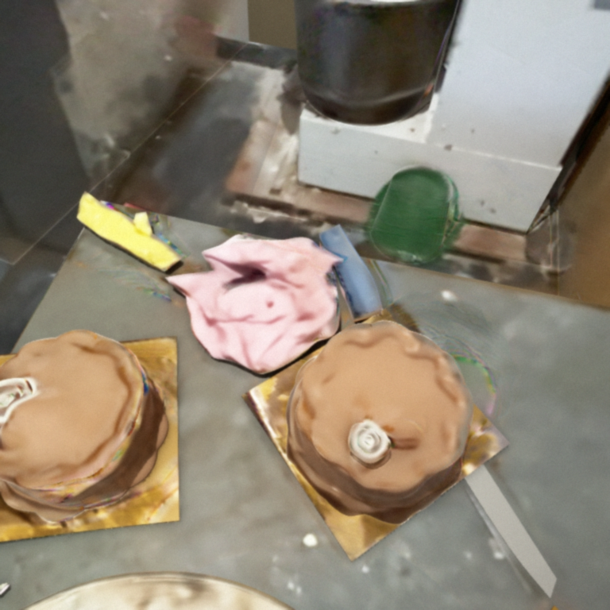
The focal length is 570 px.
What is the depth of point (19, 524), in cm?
44.7
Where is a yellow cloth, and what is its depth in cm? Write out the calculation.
Position in the image: (103, 220)
Edge pixels: (119, 247), (139, 212)
Size in pixels = √((139 − 119)² + (247 − 212)²) = 40 px
Real size ≈ 4.2 cm
Distance from the camera = focal length × real size / size in pixels = 570 × 4.2 / 40 = 59.9 cm
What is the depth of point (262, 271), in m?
0.565
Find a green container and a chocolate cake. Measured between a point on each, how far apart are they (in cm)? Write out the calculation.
Green container: at (415, 214), depth ≈ 156.0 cm
Chocolate cake: at (376, 428), depth ≈ 41.8 cm
Gap across the image ≈ 41.9 cm
Depth gap = 156.0 − 41.8 = 114.2 cm
Straight-line distance = √(gap across the image² + depth gap²) = √(41.9² + 114.2²) = 121.6 cm
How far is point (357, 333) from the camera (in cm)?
46.9
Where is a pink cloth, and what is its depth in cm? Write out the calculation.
Position in the image: (252, 324)
Edge pixels: (193, 333), (343, 259)
Size in pixels = √((343 − 193)² + (333 − 259)²) = 167 px
Real size ≈ 16.6 cm
Distance from the camera = focal length × real size / size in pixels = 570 × 16.6 / 167 = 56.7 cm
